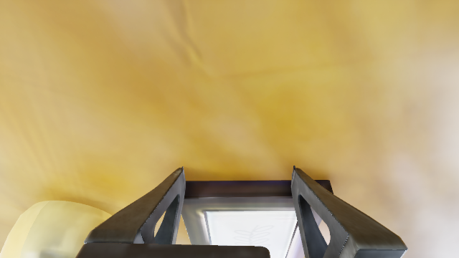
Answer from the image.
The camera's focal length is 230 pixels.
Query: What horizontal-and-vertical displacement aligns the gripper with the spot at pixel (x=292, y=254)? I need it in inches.
Result: right: 2.2; down: 4.2
Query: what sideways move puts the gripper in line with the spot at pixel (x=293, y=253)? I need it in inches.
Result: right: 2.2
Query: Looking at the image, is the spot at pixel (x=288, y=249) situated on the gripper's left or right?
Result: right
Query: In this camera frame, is the spot at pixel (x=293, y=253) above or below where the gripper is pointing, i.e. should it move up or down?
Result: down
Query: In the image seen by the wrist camera, must the arm shift upward or downward to aim at the spot at pixel (x=288, y=249)?
Result: down
